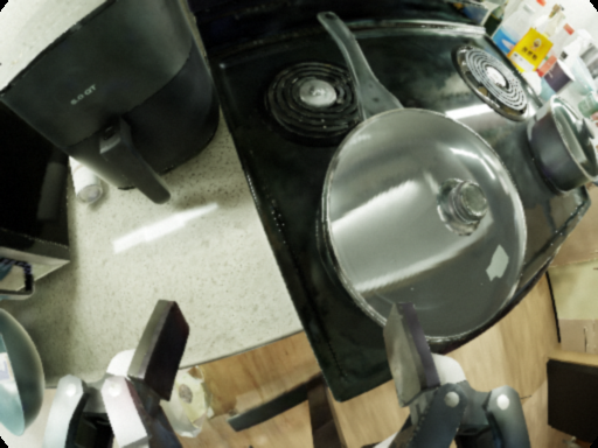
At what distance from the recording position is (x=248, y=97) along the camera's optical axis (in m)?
0.356

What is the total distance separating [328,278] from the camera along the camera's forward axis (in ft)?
0.974

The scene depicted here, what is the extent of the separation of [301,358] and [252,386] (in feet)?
0.954

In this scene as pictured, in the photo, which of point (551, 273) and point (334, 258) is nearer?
point (334, 258)

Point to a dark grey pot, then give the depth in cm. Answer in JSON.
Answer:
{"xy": [542, 142], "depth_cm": 30.3}

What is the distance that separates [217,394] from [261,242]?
1143mm

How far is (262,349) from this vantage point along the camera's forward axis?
3.618 feet

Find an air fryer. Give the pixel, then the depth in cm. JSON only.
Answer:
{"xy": [196, 103], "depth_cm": 30.9}

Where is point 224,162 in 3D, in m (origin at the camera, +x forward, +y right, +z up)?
(0.386, -0.119, 0.098)

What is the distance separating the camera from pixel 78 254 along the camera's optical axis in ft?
1.134

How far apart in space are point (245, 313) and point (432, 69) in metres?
0.552

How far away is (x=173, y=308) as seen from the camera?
0.087 m

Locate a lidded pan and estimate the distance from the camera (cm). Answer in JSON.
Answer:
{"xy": [419, 229], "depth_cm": 20.9}

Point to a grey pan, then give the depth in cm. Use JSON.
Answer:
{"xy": [373, 93], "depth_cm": 27.0}

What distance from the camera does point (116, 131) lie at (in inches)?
8.92

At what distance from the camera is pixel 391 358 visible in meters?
0.083

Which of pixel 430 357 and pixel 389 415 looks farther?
pixel 389 415

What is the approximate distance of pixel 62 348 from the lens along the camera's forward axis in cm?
30.0

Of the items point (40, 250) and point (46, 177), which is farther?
point (46, 177)

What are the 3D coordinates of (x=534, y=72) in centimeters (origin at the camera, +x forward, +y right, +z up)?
(39.6, 66.5, 42.7)

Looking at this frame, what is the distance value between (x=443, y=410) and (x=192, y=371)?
136.8cm
